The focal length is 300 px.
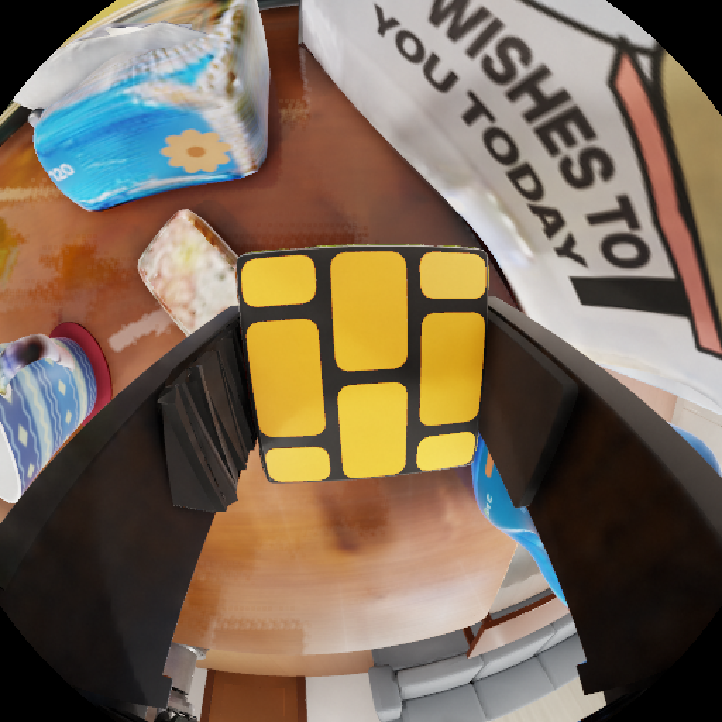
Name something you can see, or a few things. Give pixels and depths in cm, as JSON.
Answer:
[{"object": "blue tissue pack", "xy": [189, 86], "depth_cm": 7.1}, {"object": "puzzle cube", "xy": [326, 365], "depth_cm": 6.0}]

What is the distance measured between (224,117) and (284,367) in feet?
0.425

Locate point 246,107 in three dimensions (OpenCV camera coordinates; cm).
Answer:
(-5.4, -11.8, 9.8)

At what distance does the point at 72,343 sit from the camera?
0.149m

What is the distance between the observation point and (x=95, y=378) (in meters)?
0.163

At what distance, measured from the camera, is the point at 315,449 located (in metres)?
0.064

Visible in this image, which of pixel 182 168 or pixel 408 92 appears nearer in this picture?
pixel 408 92

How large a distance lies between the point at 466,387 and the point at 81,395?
0.758 feet

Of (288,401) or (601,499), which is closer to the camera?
(601,499)

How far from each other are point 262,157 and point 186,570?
0.192 m

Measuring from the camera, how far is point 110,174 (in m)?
0.107

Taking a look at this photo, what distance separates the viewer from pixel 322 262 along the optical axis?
55 mm

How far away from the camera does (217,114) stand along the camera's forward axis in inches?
3.66

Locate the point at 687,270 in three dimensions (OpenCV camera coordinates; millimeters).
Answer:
(115, -32, 57)

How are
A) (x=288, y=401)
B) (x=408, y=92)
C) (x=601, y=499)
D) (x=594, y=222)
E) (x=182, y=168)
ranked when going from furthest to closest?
(x=182, y=168), (x=408, y=92), (x=594, y=222), (x=288, y=401), (x=601, y=499)

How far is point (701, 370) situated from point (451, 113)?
0.526ft

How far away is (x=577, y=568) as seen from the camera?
0.028 meters

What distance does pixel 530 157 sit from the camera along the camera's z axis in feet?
0.288
